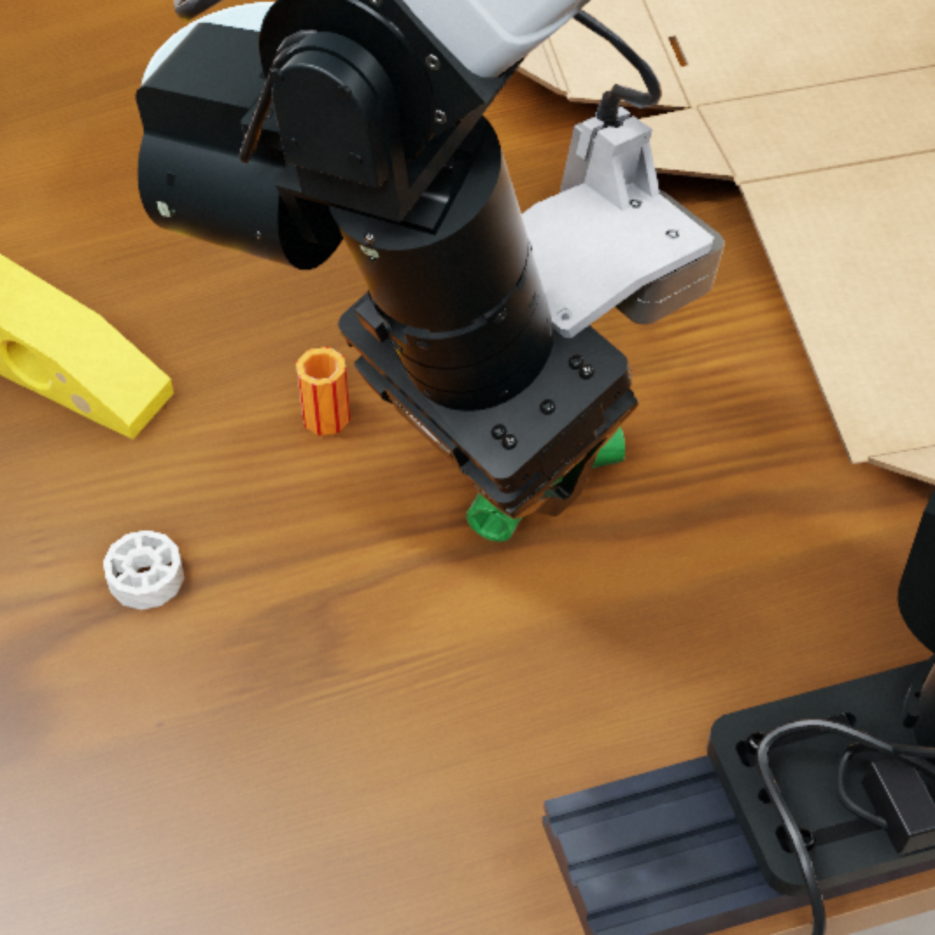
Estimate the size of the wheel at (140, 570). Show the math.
Actual size ≈ 3.3 cm
Edge pixels: (105, 577), (182, 562)
Size in pixels = √((182 - 105)² + (577 - 562)²) = 78 px
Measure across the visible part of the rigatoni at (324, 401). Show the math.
Actual size ≈ 3.9 cm
Edge pixels: (318, 348), (329, 433)
Size in pixels = √((329 - 318)² + (433 - 348)²) = 86 px
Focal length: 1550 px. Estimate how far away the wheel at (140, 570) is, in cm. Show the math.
Distance = focal length × actual size / size in pixels = 1550 × 3.3 / 78 = 65.6 cm
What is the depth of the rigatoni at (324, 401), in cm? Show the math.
Distance = focal length × actual size / size in pixels = 1550 × 3.9 / 86 = 70.3 cm
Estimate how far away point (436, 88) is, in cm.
42.0
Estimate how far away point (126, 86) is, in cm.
83.8
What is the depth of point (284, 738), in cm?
61.9
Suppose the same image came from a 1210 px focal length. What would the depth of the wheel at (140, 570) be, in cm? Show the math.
Distance = focal length × actual size / size in pixels = 1210 × 3.3 / 78 = 51.2 cm
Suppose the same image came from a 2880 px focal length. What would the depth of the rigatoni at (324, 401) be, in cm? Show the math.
Distance = focal length × actual size / size in pixels = 2880 × 3.9 / 86 = 130.6 cm
